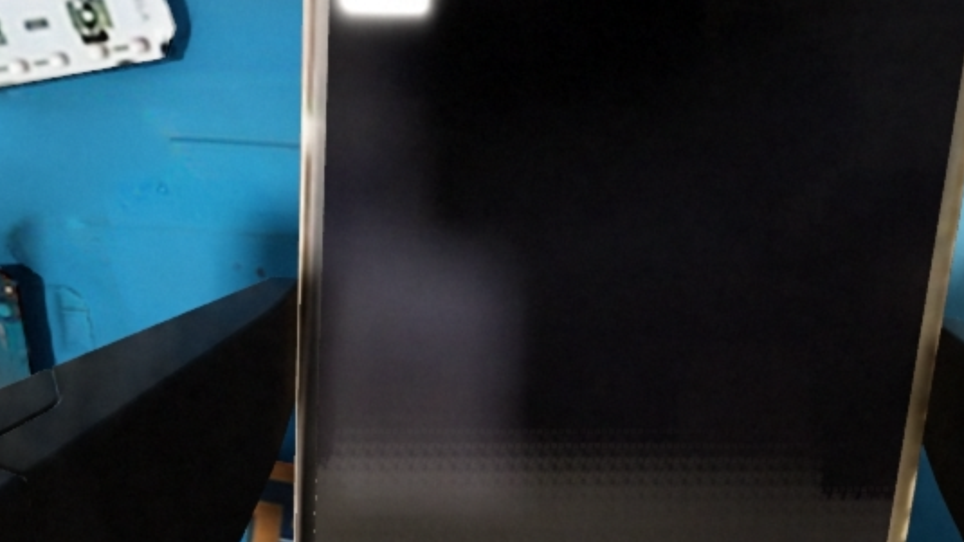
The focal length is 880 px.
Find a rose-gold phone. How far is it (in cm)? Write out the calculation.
Pixel: (660, 125)
Opposite edges: (299, 200), (960, 211)
Apparent span = √((960 − 299)² + (211 − 200)²) = 661 px
Actual span ≈ 7.4 cm
Distance from the camera = focal length × actual span / apparent span = 880 × 7.4 / 661 = 9.9 cm
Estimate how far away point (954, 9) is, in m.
0.10
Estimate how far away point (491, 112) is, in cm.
9.7
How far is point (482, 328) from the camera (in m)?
0.10
